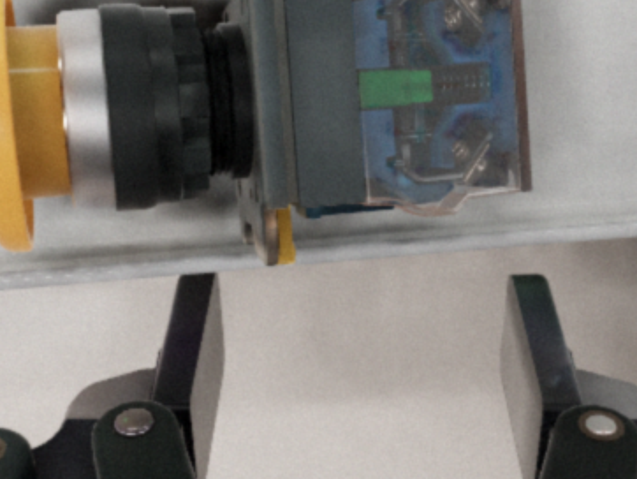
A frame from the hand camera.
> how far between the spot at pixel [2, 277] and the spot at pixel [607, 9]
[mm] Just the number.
111
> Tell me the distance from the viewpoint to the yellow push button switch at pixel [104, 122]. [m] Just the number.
0.136
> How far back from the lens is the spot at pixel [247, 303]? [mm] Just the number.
245
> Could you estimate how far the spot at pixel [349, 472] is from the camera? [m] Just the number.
0.253
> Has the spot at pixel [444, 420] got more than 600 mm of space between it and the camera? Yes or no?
No.
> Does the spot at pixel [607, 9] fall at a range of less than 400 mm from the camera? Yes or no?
Yes.
